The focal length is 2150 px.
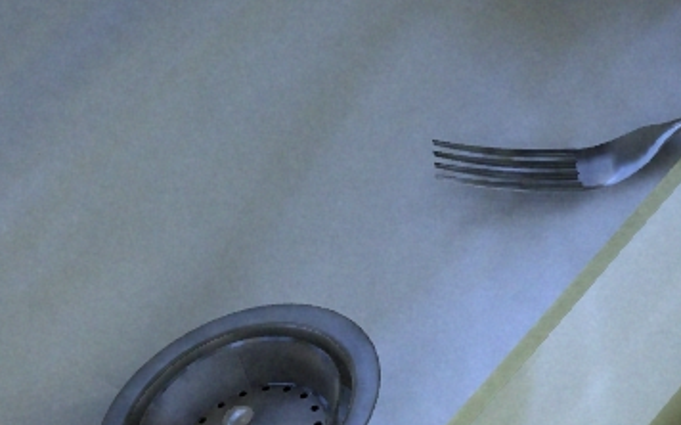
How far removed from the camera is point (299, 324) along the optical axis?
76.1cm

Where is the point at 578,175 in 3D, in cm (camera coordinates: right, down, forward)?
(8.3, -1.3, 75.9)

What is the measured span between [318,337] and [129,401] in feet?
0.234

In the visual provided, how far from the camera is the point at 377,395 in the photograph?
718mm

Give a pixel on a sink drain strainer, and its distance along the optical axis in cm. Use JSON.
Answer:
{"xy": [155, 372], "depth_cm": 76.9}

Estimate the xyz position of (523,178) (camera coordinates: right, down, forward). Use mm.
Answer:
(64, -12, 759)

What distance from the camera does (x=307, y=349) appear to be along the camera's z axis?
2.471 feet

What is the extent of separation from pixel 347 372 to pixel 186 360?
0.060m

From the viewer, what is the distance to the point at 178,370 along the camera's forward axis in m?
0.771

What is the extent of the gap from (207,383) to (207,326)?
0.022 metres

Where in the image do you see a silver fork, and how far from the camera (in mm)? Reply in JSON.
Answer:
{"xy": [634, 152], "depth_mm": 756}

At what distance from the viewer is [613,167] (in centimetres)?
75.7

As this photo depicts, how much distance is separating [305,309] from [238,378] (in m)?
0.035

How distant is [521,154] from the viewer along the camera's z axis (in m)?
0.770

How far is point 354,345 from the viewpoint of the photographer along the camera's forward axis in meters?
0.741

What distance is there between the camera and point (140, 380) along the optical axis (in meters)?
0.768
